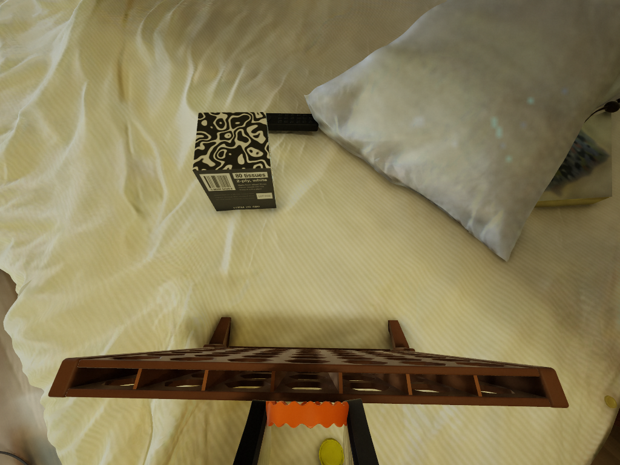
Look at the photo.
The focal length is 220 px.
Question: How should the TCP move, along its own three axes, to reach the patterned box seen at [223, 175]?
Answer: Left by 0.130 meters; up by 0.124 meters; forward by 0.270 meters.

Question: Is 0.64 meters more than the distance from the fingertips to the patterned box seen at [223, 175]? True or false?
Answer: True.

